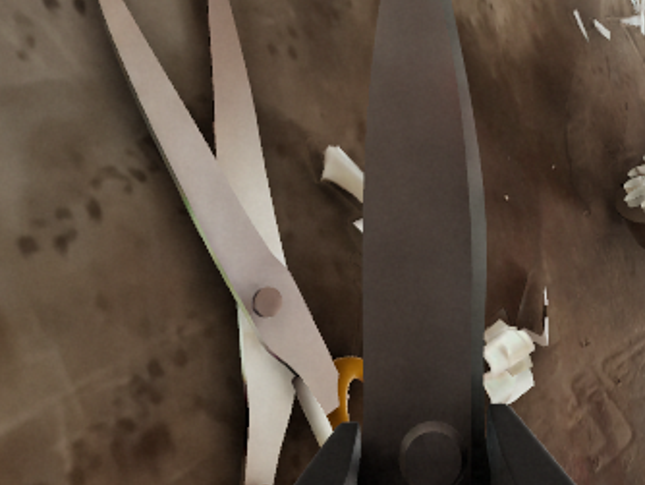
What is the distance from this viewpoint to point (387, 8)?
107mm

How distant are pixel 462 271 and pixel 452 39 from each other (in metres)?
0.036

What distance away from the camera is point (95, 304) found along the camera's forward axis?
0.669 feet

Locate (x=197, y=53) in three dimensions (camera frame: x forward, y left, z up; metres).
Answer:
(0.232, 0.039, 0.060)

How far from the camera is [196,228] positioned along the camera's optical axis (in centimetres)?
22.3

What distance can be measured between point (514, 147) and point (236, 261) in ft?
0.516

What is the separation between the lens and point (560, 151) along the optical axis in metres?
0.339

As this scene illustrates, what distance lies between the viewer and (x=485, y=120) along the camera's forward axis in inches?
12.17

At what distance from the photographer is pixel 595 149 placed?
0.358 metres

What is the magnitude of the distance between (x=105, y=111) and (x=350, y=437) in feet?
0.467

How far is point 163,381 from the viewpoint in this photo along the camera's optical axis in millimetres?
211

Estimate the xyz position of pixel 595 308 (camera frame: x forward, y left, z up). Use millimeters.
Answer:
(336, -132, -32)

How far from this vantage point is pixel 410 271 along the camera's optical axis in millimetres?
106

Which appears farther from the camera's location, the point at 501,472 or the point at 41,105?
the point at 41,105

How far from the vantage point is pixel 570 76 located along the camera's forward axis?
355 mm

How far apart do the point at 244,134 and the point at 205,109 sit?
1.4 cm

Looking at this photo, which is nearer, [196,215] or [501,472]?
[501,472]

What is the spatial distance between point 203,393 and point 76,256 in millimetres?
52

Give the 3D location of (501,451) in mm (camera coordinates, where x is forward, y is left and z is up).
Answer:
(90, -22, -26)
